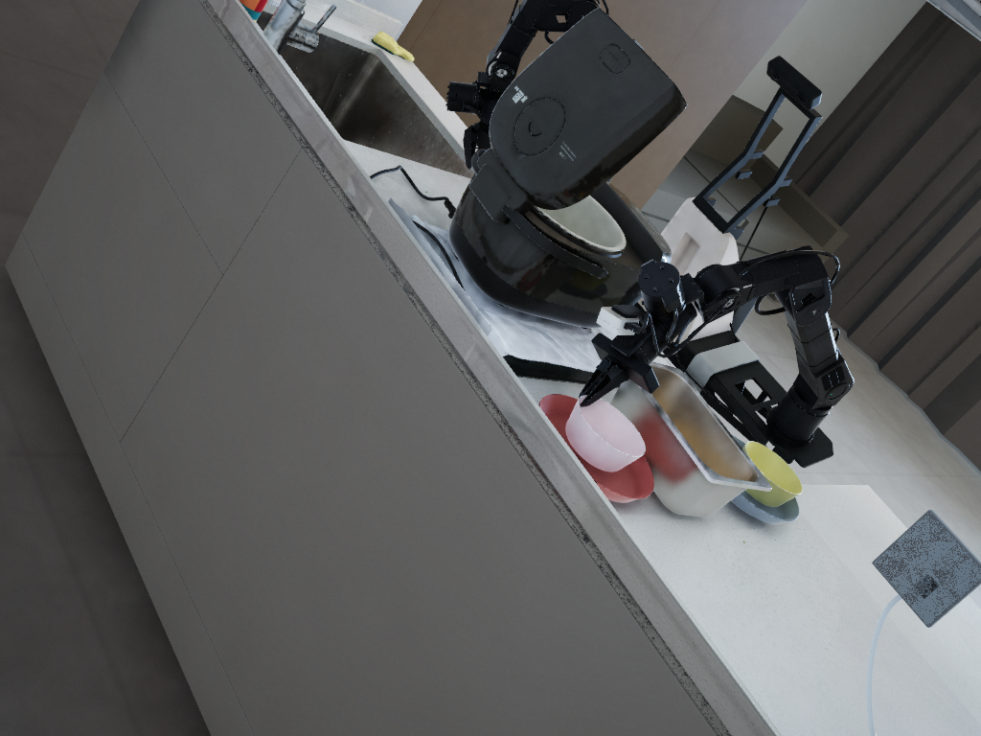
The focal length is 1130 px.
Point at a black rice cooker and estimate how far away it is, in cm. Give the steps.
Position in the image: (602, 93)
Edges: (536, 316), (627, 34)
Size in the image = sqrt((627 - 536)^2 + (316 - 34)^2) = 296 px
Real size: about 44.8 cm
Depth = focal length * real size / size in the image = 1130 * 44.8 / 296 = 171.0 cm
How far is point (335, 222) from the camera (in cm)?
181.3
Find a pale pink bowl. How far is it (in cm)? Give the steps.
Position in the image: (605, 428)
Edges: (574, 407), (630, 463)
Size in the image = sqrt((630 - 574)^2 + (463 - 407)^2) = 79 px
Real size: about 10.7 cm
Depth = focal length * real size / size in the image = 1130 * 10.7 / 79 = 153.1 cm
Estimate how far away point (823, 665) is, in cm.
155.0
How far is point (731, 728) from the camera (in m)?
1.289
